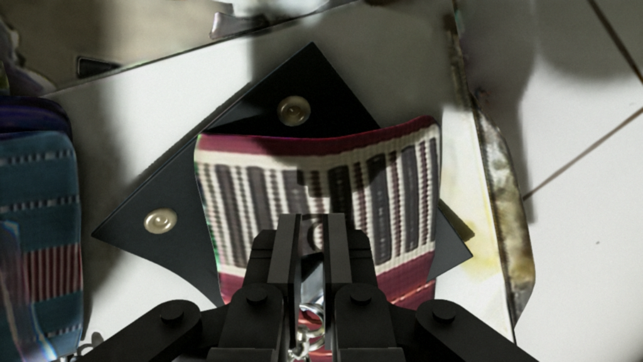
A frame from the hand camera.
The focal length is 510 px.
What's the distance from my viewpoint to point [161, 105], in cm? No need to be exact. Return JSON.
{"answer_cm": 21}
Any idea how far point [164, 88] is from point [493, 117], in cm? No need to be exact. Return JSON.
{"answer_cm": 32}
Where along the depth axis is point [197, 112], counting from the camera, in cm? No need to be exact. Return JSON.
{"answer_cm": 21}
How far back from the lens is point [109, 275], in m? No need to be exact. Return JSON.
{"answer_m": 0.24}
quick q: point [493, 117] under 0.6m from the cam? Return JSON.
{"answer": true}
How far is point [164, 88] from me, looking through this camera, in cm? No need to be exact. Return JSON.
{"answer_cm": 20}
